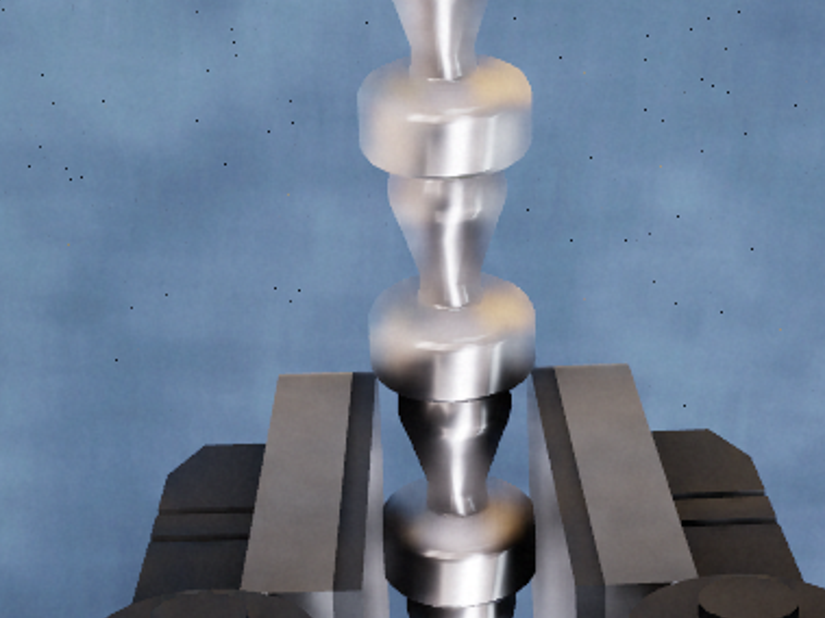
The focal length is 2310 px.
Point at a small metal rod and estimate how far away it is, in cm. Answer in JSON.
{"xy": [482, 125], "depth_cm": 14.1}
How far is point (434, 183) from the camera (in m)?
0.145
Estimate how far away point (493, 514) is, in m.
0.156
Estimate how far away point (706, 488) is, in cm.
14.4
